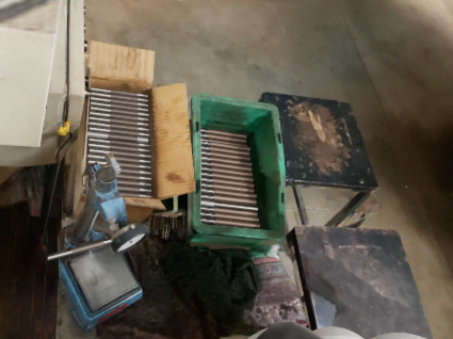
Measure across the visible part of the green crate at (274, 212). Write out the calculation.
True size ≈ 31.3 cm
Opposite edges: (236, 98), (236, 246)
Apparent size = 246 - 98 = 148 px
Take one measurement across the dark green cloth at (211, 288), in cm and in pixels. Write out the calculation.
True size ≈ 13.9 cm
Opposite edges: (208, 319), (216, 249)
Apparent size = √((216 - 208)² + (319 - 249)²) = 70 px
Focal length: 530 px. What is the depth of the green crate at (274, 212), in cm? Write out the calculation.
Distance = focal length · true size / apparent size = 530 · 31.3 / 148 = 112.1 cm
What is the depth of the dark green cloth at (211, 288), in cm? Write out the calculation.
Distance = focal length · true size / apparent size = 530 · 13.9 / 70 = 105.2 cm
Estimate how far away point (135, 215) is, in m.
1.073
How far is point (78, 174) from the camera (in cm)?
107.5
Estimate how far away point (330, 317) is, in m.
1.218
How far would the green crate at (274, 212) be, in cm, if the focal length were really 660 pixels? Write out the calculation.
Distance = focal length · true size / apparent size = 660 · 31.3 / 148 = 139.6 cm
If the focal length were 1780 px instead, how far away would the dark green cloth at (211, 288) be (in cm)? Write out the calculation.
Distance = focal length · true size / apparent size = 1780 · 13.9 / 70 = 353.5 cm
